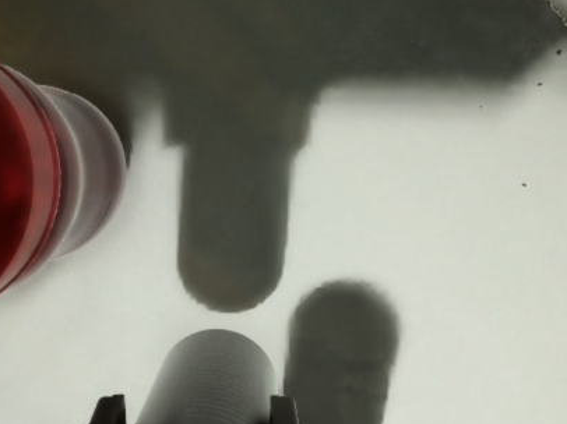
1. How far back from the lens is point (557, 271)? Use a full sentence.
The photo places point (557, 271) at a depth of 283 mm.
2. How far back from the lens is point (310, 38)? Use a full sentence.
The photo places point (310, 38) at a depth of 268 mm.
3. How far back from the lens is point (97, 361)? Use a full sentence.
The photo places point (97, 361) at a depth of 278 mm.
